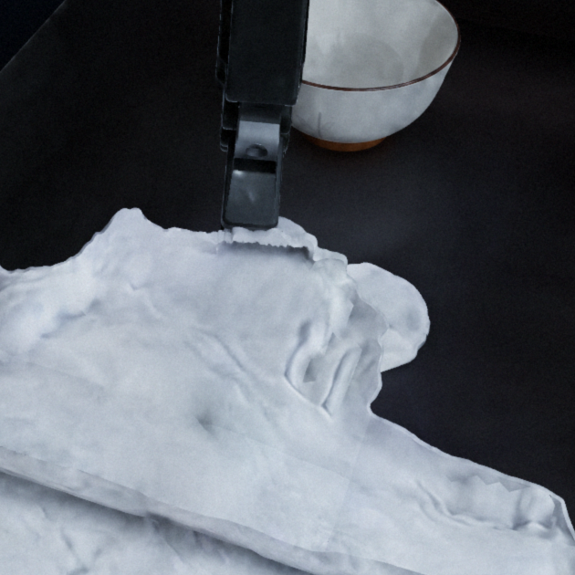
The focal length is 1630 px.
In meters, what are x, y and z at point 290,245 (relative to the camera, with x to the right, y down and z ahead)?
(0.001, -0.016, 0.622)

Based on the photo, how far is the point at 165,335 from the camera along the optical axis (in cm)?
62.1

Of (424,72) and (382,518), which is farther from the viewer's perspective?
(424,72)

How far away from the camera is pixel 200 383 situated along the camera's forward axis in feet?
2.035

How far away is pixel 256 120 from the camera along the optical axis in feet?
2.030

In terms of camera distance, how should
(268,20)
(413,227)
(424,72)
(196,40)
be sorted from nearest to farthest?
(268,20)
(413,227)
(424,72)
(196,40)

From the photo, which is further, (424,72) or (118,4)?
(118,4)

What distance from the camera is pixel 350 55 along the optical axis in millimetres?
874

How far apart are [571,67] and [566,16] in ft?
0.145

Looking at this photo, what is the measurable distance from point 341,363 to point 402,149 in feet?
0.819

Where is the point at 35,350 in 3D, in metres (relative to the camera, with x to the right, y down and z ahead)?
(-0.096, 0.024, 0.621)

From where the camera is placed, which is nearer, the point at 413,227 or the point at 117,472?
the point at 117,472

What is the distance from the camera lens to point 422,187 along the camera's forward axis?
823mm

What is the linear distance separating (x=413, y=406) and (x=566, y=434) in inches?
2.57

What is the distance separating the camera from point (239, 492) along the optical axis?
0.606m

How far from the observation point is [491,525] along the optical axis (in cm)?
60.4

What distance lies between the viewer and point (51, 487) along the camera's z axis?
0.638 metres

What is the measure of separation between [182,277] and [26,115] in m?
0.267

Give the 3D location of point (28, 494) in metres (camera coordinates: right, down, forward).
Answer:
(-0.101, 0.081, 0.635)

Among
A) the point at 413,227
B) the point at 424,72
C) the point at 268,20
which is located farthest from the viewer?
the point at 424,72

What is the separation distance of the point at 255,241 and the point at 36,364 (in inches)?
3.78

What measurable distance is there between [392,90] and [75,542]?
0.933 ft

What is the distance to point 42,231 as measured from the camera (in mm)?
785
